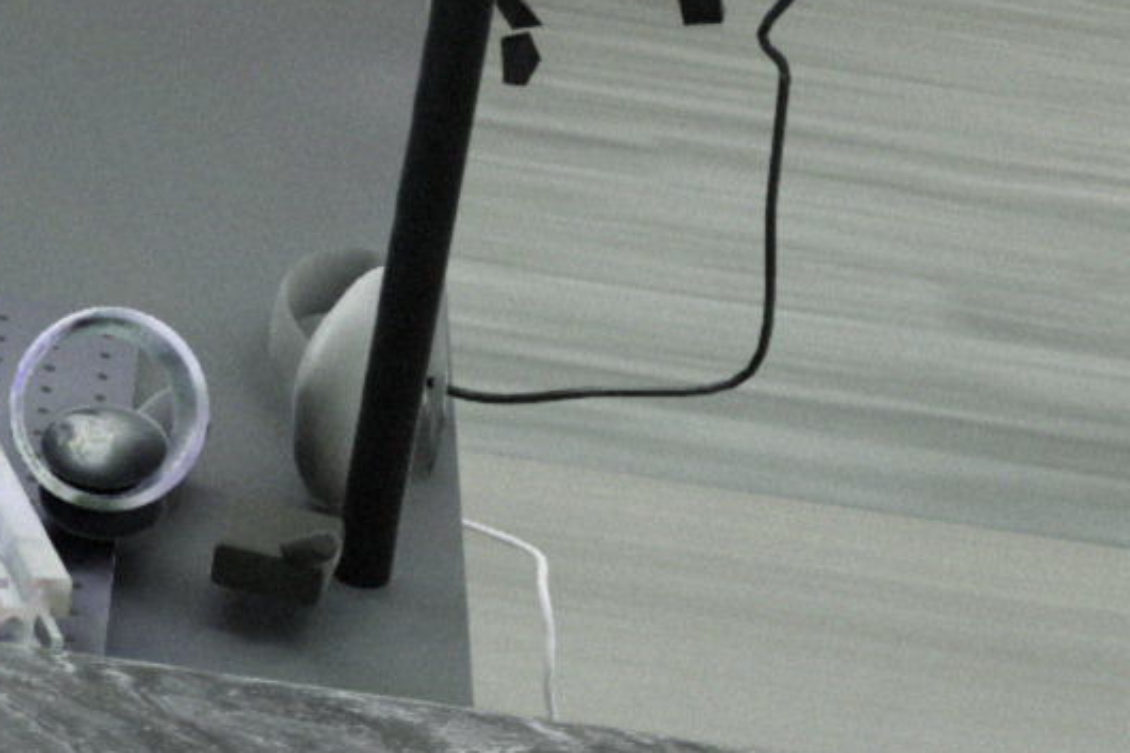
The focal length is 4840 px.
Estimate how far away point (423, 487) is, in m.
2.25
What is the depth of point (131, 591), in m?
2.10
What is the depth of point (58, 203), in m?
2.51
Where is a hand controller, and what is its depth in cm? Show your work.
Position in the image: (111, 466)
Edges: (46, 511), (161, 323)
Span in the image = sqrt((161 - 46)^2 + (511 - 323)^2) = 220 px
True span: about 9.5 cm
Distance = focal length * true span / span in the image = 4840 * 9.5 / 220 = 209.0 cm
